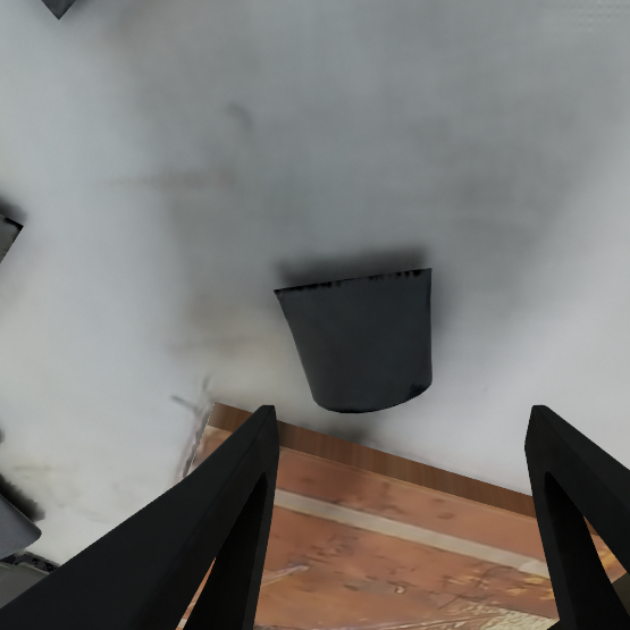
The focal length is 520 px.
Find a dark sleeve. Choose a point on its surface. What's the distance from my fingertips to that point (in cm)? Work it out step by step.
Where the fingertips would meet: pixel (402, 425), depth ≈ 12.4 cm
Dark sleeve: pixel (330, 322), depth ≈ 13.7 cm
Ahead = object depth - fingertip depth = 13.7 - 12.4 = 1.3 cm
Right of the fingertips ≈ -1.8 cm
Down from the fingertips ≈ -2.4 cm
Straight-line distance = sqrt(ahead^2 + right^2 + down^2) = sqrt(1.3^2 + (-1.8)^2 + (-2.4)^2) = 3.3 cm
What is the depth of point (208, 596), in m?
0.099
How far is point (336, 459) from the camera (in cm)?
17.3
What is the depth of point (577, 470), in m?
0.094
